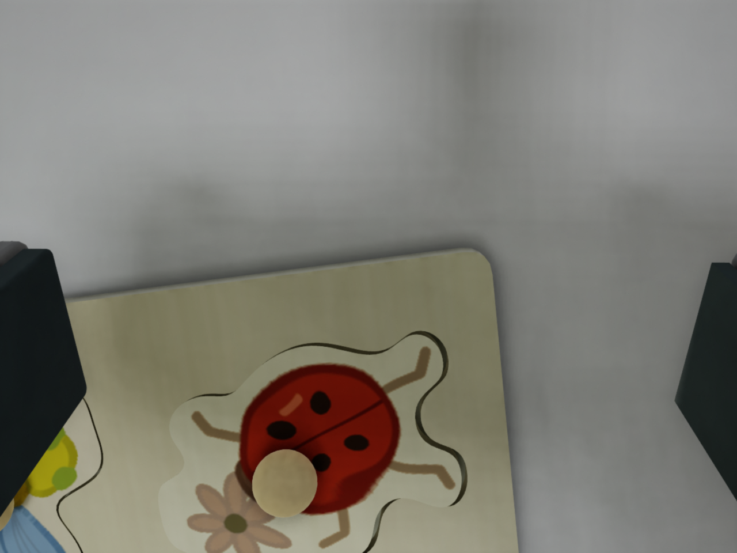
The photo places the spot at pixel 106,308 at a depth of 5 inches.
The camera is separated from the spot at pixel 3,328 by 3 inches.
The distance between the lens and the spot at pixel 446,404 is 5 inches.
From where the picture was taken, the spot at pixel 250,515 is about 5 inches away.
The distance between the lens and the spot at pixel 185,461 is 5 inches.
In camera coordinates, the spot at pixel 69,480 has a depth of 5 inches.
